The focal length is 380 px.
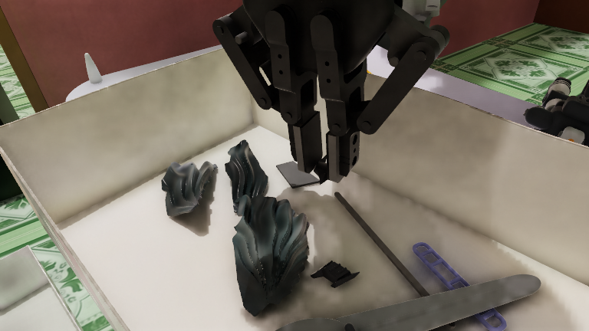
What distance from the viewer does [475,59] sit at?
1.147m

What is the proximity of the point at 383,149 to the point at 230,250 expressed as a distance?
129 millimetres

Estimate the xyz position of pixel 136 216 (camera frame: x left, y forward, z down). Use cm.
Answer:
(11.3, 27.3, 3.6)

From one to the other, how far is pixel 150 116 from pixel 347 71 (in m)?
0.174

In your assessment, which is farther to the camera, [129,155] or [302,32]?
[129,155]

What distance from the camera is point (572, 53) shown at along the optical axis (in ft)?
3.756

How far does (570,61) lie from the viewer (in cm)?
109.6

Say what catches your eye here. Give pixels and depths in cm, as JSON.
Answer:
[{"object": "thin grey strip", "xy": [399, 264], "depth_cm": 22.4}]

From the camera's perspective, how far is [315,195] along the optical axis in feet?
0.923

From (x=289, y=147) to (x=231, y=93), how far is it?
72 mm

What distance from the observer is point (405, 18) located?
0.563 ft

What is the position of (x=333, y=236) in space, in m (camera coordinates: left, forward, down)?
(-0.025, 0.248, 0.046)

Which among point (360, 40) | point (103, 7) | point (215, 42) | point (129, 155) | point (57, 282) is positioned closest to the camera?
point (360, 40)

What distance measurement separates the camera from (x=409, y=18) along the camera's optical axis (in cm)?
17.3

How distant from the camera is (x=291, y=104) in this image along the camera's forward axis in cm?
22.4

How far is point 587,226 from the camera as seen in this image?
199mm

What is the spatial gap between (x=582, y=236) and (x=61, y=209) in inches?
12.74

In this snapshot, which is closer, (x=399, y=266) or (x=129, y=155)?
(x=399, y=266)
